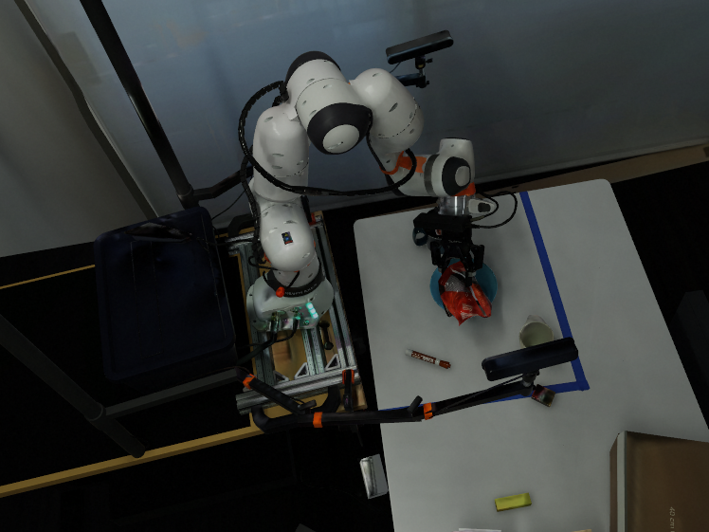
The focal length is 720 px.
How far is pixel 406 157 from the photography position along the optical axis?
1.60 metres

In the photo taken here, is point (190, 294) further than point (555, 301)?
No

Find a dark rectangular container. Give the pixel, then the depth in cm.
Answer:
(136,311), 170.9 cm

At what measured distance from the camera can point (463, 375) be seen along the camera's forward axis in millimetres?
1813

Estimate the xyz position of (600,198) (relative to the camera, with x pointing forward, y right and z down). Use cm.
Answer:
(205.4, 70.6, -19.3)

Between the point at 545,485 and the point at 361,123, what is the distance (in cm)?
94.2

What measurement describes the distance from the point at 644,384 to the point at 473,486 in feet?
1.61

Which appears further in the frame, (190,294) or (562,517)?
(190,294)

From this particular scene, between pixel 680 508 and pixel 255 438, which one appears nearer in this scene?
pixel 680 508

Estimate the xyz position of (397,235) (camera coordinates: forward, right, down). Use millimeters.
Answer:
(2074, 125, -88)

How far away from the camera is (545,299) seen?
190.1 centimetres

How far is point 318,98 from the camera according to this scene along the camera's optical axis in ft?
4.16

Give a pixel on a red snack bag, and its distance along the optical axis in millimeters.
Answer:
(475, 300), 1730 millimeters

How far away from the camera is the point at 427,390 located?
180.3 centimetres

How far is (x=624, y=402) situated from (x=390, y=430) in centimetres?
56.6

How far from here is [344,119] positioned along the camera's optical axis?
1246 mm

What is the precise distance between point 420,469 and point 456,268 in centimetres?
49.1

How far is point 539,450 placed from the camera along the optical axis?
168.5cm

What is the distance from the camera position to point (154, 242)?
71.64 inches
